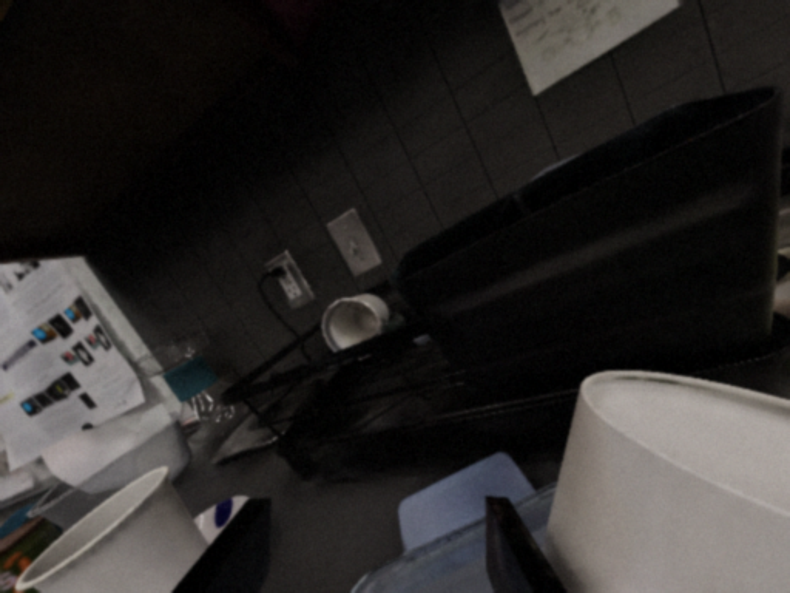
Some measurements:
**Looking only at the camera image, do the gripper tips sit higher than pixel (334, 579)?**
yes

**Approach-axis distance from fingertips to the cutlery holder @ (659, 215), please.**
0.3 inches

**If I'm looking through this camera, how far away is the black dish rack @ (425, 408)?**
10.5 inches

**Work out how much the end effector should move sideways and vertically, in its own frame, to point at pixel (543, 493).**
right by 3.3 inches, down by 1.2 inches

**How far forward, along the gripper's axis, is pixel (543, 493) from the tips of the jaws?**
2.4 inches

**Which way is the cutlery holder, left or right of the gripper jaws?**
right

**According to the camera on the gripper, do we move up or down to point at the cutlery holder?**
up

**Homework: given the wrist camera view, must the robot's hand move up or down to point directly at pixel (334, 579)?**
down

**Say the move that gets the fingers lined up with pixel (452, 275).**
right by 1.3 inches, up by 3.2 inches

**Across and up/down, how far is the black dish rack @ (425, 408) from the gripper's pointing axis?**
right by 1.4 inches, down by 1.2 inches

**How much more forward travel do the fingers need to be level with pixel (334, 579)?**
3.7 inches

